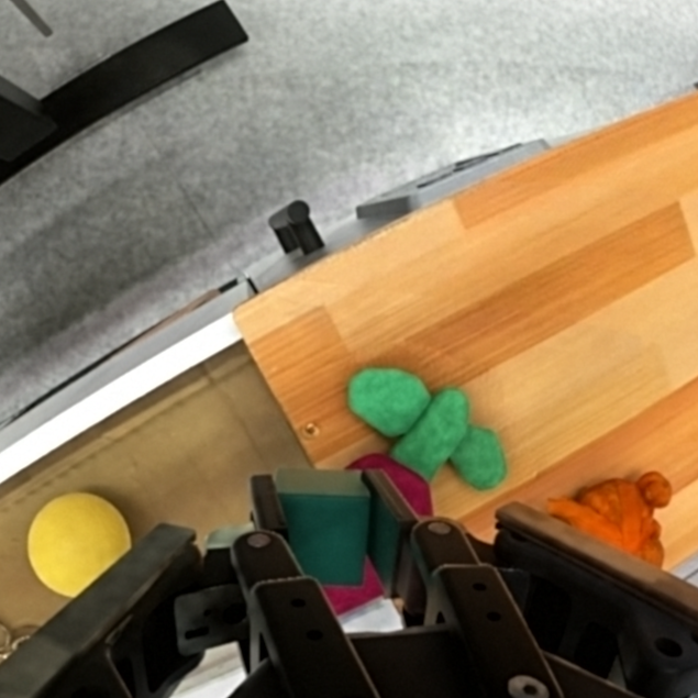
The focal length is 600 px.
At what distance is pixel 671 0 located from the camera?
2.784 ft

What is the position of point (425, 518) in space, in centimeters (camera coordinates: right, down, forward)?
(2.0, 4.1, 14.4)

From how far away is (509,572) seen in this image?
0.400 feet

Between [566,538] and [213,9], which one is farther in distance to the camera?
[213,9]

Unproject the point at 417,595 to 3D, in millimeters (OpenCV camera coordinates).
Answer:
(17, 55, 128)

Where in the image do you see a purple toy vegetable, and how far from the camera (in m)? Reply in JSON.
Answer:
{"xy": [483, 454], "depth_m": 0.262}

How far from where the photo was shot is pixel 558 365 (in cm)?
27.2

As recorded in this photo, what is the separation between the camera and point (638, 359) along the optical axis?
28.0 centimetres

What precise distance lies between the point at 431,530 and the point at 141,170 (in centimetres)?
74.6

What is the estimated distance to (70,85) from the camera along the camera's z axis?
2.218ft

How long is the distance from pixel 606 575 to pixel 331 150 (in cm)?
75.8

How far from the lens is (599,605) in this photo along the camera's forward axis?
0.106 m

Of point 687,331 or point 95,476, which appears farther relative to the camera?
point 95,476

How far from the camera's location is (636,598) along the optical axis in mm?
104

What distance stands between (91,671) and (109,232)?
30.27 inches

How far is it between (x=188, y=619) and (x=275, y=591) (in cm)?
2.7

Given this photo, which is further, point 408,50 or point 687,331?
point 408,50

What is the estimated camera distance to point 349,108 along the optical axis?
2.593ft
